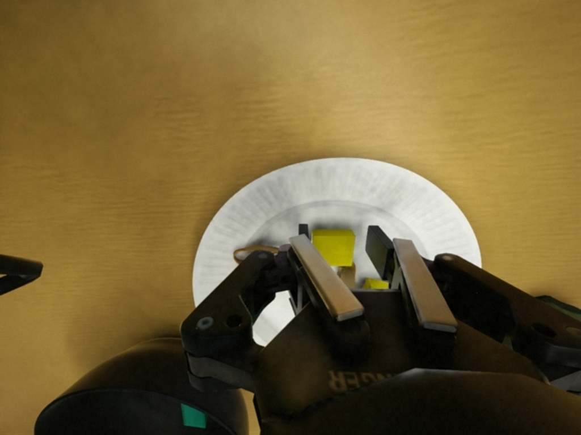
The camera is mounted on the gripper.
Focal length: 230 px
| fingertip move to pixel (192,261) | 121 millimetres left, 33 millimetres down and 12 millimetres forward |
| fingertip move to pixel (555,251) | 183 millimetres right, 19 millimetres down and 17 millimetres forward |
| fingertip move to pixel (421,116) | 53 millimetres right, 83 millimetres up and 16 millimetres forward |
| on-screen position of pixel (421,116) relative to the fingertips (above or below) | above |
